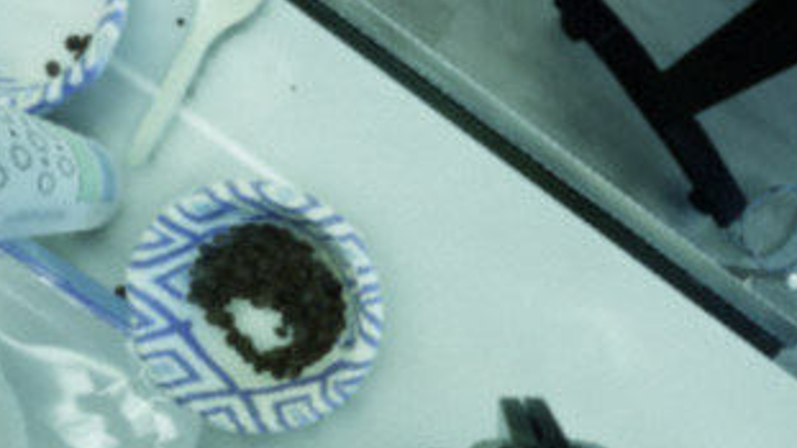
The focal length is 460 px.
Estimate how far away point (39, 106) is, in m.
0.26
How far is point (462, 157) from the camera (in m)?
0.29
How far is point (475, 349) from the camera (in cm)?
30.8
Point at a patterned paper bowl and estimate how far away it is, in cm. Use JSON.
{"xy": [224, 400], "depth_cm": 28.7}
